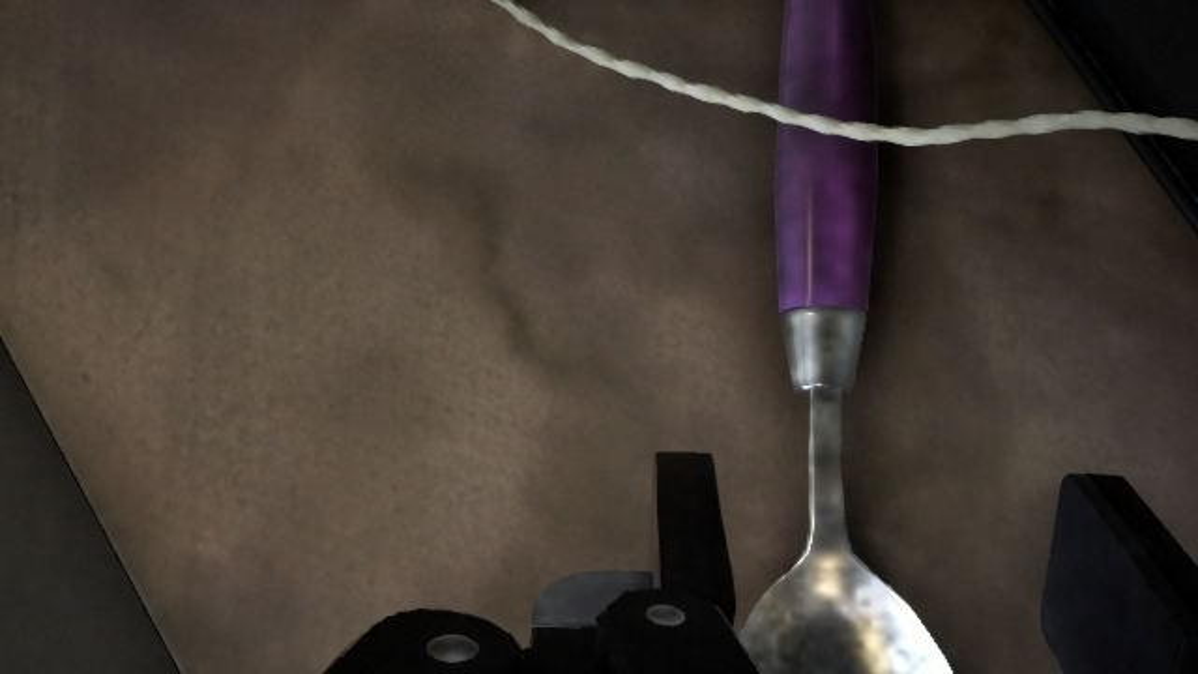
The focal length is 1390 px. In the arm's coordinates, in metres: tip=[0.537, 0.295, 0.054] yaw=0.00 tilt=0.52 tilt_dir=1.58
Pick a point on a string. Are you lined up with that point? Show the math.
String: pixel (1049, 122)
Where the gripper would land: (832, 547)
Offset right in the picture ≈ 0.020 m
Offset up in the picture ≈ 0.051 m
Picture right, in the arm's axes = (cos(yaw), sin(yaw)) = (cos(0.00), sin(0.00)) = (1.000, 0.000)
Picture up, in the arm's axes = (-sin(yaw), cos(yaw)) = (0.000, 1.000)
Move = offset right * picture right + offset up * picture up = 0.020 * (1.000, 0.000) + 0.051 * (0.000, 1.000) = (0.020, 0.051) m
Target = tip + move = (0.537, 0.295) + (0.020, 0.051) = (0.557, 0.346) m
Length of the move = sqrt(0.020^2 + 0.051^2) = 0.055 m
Lined up (within 0.02 m)? 0.055 >= 0.02, so no
